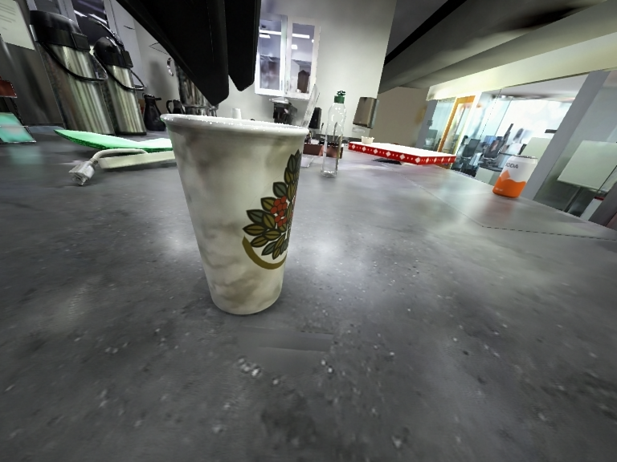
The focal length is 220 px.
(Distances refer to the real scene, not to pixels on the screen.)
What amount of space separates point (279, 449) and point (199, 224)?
135 mm

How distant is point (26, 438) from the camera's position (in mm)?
107

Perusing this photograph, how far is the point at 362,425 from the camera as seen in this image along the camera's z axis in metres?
0.125

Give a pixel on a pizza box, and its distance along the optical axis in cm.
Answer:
(398, 152), 118.6 cm

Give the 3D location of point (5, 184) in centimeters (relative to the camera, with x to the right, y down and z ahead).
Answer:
(-53.4, -8.3, 38.0)

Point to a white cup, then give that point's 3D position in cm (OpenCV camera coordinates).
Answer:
[237, 202], at (-4.2, -1.7, 12.8)

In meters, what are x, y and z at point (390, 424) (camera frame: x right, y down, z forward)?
(0.048, 0.114, 0.127)

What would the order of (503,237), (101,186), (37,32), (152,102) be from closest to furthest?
(503,237), (101,186), (37,32), (152,102)

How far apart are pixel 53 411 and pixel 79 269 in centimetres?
14.4

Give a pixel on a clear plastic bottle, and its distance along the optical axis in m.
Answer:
[336, 125], 0.620 m

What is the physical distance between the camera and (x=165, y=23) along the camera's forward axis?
9.0 cm

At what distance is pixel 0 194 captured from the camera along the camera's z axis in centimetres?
34.2

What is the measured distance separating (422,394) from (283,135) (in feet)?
0.610

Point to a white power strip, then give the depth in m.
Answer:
[86,168], 0.411 m

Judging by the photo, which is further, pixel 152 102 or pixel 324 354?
pixel 152 102

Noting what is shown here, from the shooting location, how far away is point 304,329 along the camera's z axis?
0.585 feet

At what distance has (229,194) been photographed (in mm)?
125

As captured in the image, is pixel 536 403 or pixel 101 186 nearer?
pixel 536 403

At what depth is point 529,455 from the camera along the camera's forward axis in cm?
12.0

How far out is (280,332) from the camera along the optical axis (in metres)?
0.173

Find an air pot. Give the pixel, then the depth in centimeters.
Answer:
(57, 30), 70.6 centimeters

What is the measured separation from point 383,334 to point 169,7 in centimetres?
23.2
